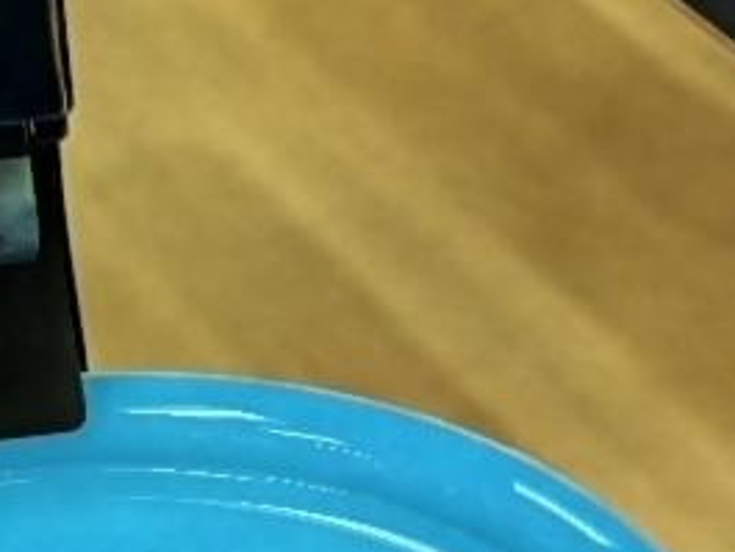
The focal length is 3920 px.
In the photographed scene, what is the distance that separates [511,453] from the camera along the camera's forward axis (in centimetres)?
49.9

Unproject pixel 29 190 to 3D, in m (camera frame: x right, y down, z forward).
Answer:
(-0.043, -0.011, 0.498)

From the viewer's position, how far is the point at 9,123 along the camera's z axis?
48.7 cm

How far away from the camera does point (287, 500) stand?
51.2 centimetres

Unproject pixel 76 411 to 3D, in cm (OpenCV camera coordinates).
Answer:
(-3.8, 1.8, 51.5)

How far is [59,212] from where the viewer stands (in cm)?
51.8

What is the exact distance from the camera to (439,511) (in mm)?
502

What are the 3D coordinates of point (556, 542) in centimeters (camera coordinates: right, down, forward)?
(2.3, 3.3, 48.9)

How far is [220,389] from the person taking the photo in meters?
0.517

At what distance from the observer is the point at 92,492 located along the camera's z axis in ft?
1.698

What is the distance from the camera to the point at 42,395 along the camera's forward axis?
514mm

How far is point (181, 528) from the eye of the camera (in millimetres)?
511
